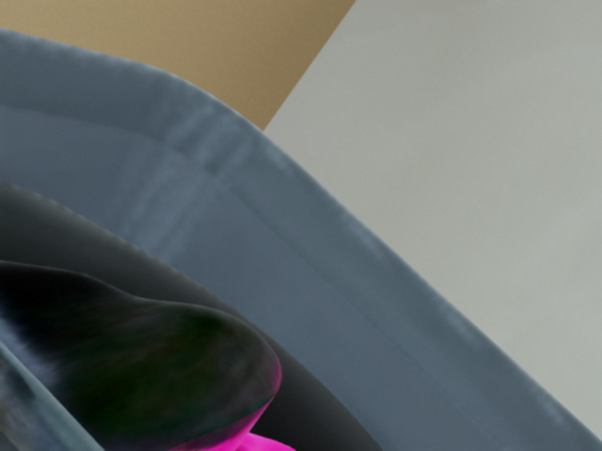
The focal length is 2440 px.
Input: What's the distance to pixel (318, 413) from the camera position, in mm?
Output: I'd estimate 1023 millimeters.
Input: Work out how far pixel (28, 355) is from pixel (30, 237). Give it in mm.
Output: I get 212 millimeters.
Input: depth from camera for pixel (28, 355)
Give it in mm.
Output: Roughly 796 millimeters from the viewpoint.
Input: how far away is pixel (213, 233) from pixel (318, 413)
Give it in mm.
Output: About 202 millimeters, straight-line.
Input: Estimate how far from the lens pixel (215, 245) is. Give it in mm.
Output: Approximately 1201 millimeters.
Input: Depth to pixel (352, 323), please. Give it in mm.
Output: It's 1165 millimeters away.
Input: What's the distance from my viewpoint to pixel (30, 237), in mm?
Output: Approximately 1004 millimeters.
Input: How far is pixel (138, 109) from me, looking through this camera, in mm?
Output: The depth is 1183 millimeters.
